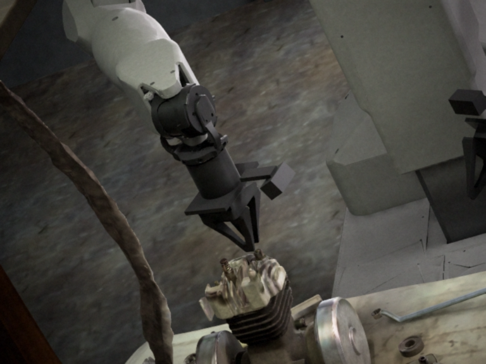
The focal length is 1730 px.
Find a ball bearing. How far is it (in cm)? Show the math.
Pixel: (416, 345)
Opposite edges: (400, 352), (422, 340)
Size in the image = √((422 − 400)² + (352 − 340)²) = 25 px
Physical size ≈ 3.5 cm
Distance = focal length × physical size ÷ size in the image = 1730 × 3.5 ÷ 25 = 242.2 cm
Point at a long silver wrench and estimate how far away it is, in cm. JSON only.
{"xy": [395, 318], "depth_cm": 243.9}
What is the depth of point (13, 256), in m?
3.904
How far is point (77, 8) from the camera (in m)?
2.530
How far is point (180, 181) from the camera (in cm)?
385.8
